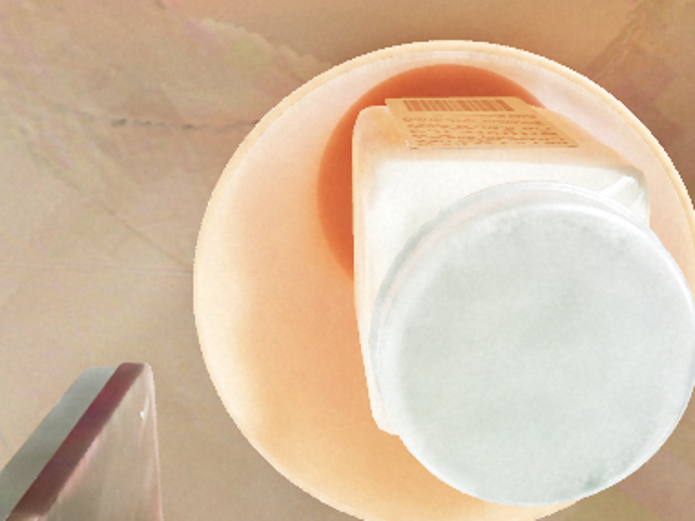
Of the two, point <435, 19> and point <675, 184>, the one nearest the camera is point <675, 184>.
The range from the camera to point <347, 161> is 264 mm.
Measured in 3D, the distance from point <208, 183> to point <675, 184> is 121 mm.
